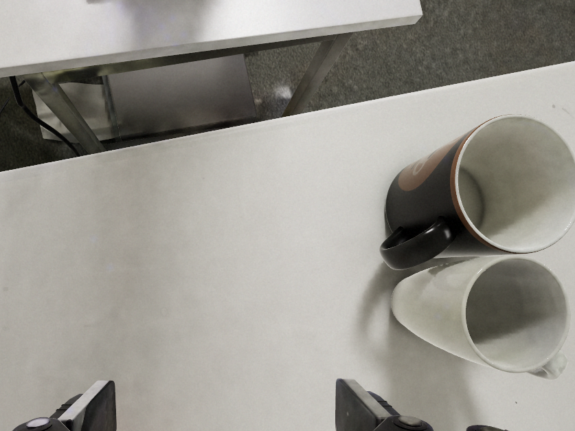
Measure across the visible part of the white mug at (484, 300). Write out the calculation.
True size ~ 6.5 cm
Endpoints: (473, 362), (493, 256)
Apparent size = sqrt((493 - 473)**2 + (362 - 256)**2) = 108 px
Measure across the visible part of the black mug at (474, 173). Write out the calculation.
True size ~ 8.3 cm
Endpoints: (469, 130), (486, 255)
Apparent size = sqrt((486 - 469)**2 + (255 - 130)**2) = 126 px
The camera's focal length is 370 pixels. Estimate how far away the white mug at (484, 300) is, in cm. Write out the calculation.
Distance from the camera = focal length * true size / apparent size = 370 * 6.5 / 108 = 22.3 cm
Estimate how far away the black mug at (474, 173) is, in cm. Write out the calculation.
Distance from the camera = focal length * true size / apparent size = 370 * 8.3 / 126 = 24.4 cm
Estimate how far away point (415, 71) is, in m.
1.297
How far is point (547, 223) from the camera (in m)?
0.255
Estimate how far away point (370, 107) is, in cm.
32.4
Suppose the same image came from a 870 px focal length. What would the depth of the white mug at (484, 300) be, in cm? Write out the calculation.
Distance from the camera = focal length * true size / apparent size = 870 * 6.5 / 108 = 52.4 cm
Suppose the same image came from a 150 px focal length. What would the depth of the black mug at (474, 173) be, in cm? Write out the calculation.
Distance from the camera = focal length * true size / apparent size = 150 * 8.3 / 126 = 9.9 cm
